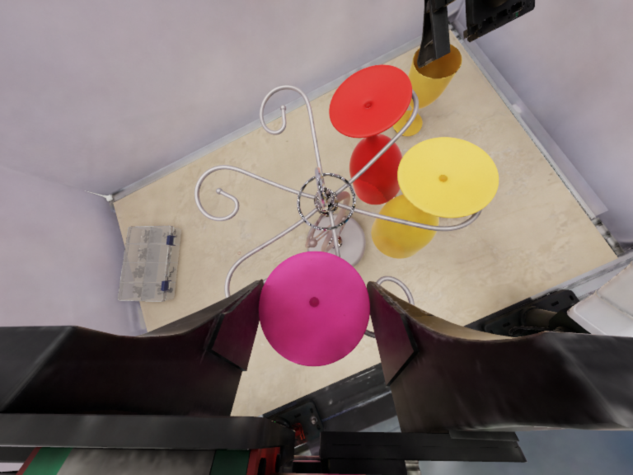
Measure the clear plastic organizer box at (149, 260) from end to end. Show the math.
True size ~ 19.5 cm
Opposite edges: (145, 300), (153, 226)
Apparent size = sqrt((153 - 145)**2 + (300 - 226)**2) = 74 px
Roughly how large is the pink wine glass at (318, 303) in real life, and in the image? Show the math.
True size ~ 7.4 cm
Opposite edges: (274, 348), (354, 268)
Apparent size = sqrt((354 - 274)**2 + (348 - 268)**2) = 113 px
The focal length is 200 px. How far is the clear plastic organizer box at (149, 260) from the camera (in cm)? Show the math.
Distance from the camera = focal length * true size / apparent size = 200 * 19.5 / 74 = 52.7 cm
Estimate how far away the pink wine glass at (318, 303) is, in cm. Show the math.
Distance from the camera = focal length * true size / apparent size = 200 * 7.4 / 113 = 13.1 cm
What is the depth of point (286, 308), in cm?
13.5
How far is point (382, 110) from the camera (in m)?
0.181
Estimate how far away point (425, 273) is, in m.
0.472
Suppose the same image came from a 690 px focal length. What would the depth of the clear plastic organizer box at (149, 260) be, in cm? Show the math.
Distance from the camera = focal length * true size / apparent size = 690 * 19.5 / 74 = 181.8 cm
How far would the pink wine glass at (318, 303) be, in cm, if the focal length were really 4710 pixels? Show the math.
Distance from the camera = focal length * true size / apparent size = 4710 * 7.4 / 113 = 308.4 cm
